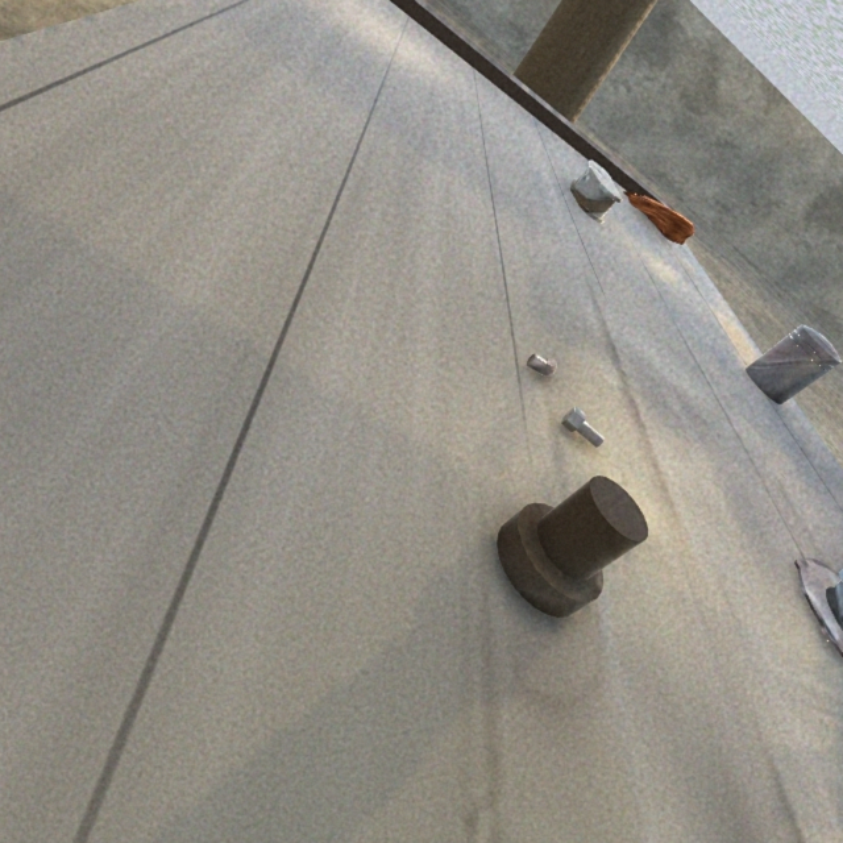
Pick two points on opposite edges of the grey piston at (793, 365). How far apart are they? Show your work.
Real span ≈ 5.3 cm
Opposite edges: (777, 343), (808, 385)
Span in pixels = √((808 − 777)² + (385 − 343)²) = 52 px
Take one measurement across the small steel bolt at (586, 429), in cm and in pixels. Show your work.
Real span ≈ 2.3 cm
Opposite edges: (566, 413), (601, 442)
Span in pixels = √((601 − 566)² + (442 − 413)²) = 45 px
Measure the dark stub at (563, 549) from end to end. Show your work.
Real span ≈ 5.0 cm
Opposite edges: (516, 589), (629, 495)
Span in pixels = √((629 − 516)² + (589 − 495)²) = 147 px
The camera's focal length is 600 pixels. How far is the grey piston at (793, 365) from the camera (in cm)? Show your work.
Distance from the camera = focal length × real span / span in pixels = 600 × 5.3 / 52 = 61.2 cm
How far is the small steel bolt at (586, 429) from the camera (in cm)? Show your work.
Distance from the camera = focal length × real span / span in pixels = 600 × 2.3 / 45 = 30.7 cm
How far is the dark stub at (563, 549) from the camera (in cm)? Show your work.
Distance from the camera = focal length × real span / span in pixels = 600 × 5.0 / 147 = 20.4 cm
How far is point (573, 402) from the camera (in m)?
0.335
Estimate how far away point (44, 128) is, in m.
0.220
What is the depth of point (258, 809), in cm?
12.0
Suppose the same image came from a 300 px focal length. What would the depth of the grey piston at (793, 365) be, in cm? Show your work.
Distance from the camera = focal length × real span / span in pixels = 300 × 5.3 / 52 = 30.6 cm
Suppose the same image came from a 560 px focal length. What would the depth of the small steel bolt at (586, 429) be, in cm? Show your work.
Distance from the camera = focal length × real span / span in pixels = 560 × 2.3 / 45 = 28.6 cm
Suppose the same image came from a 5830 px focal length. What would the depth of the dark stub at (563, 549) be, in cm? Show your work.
Distance from the camera = focal length × real span / span in pixels = 5830 × 5.0 / 147 = 198.3 cm
